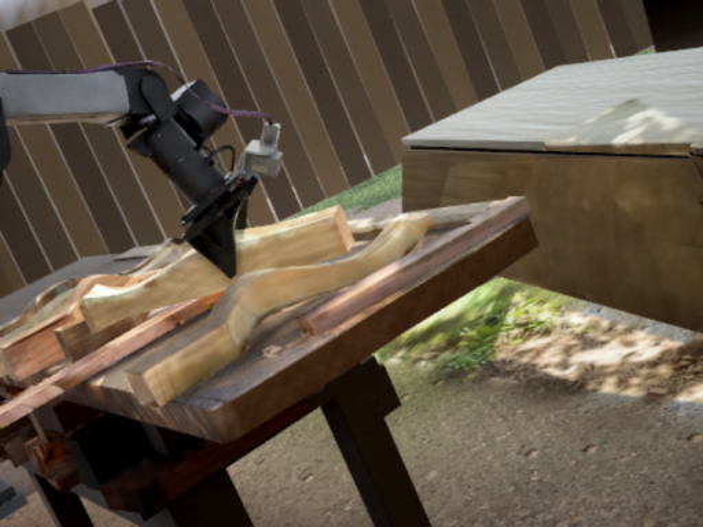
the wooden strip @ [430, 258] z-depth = 1.26m
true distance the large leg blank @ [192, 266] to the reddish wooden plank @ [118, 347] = 0.17m
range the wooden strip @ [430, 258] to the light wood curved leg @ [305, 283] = 0.16m
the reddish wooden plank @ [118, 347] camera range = 1.47m
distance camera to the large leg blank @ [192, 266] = 1.40m
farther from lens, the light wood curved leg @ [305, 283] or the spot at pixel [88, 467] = The spot at pixel [88, 467]
